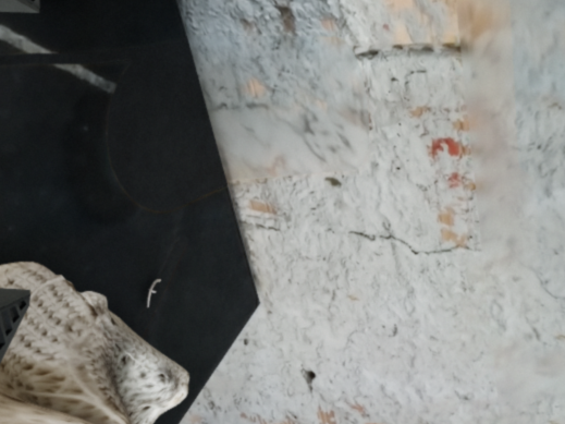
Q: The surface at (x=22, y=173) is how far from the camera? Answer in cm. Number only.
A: 47.2
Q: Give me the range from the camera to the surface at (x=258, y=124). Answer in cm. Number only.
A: 66.1
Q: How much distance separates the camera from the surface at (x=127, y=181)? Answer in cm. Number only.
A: 56.7
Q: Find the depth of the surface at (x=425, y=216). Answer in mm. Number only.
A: 640
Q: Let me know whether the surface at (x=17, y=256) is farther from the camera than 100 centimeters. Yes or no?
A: No
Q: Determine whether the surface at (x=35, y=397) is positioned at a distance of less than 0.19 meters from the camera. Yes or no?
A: No
